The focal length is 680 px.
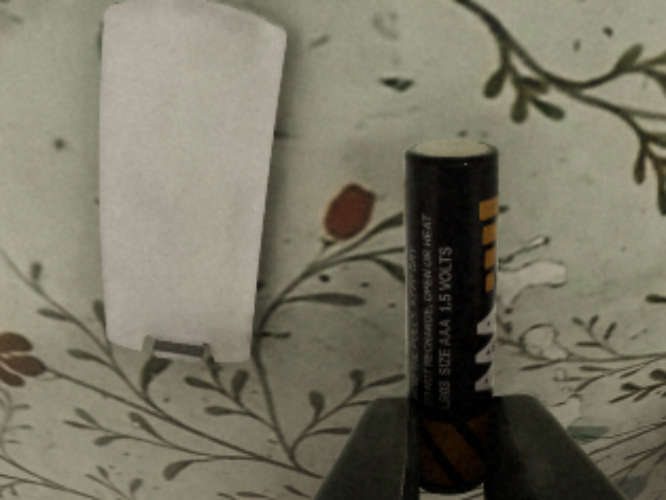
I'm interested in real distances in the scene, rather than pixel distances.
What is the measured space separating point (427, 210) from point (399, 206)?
39mm

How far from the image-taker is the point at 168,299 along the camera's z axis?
11.0 centimetres

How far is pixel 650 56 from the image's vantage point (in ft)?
0.304

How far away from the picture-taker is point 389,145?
101 millimetres

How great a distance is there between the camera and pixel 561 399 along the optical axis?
0.138m

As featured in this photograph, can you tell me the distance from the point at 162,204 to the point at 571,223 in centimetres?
6.6

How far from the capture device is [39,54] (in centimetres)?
9.2

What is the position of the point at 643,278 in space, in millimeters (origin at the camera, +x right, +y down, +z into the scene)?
(57, 7, 119)

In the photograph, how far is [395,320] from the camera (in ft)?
0.401

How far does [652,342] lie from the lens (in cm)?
13.0

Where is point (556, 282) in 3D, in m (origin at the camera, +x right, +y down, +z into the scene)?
(0.040, 0.007, 0.118)

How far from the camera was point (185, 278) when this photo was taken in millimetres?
108

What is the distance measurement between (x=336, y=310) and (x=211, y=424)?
41mm
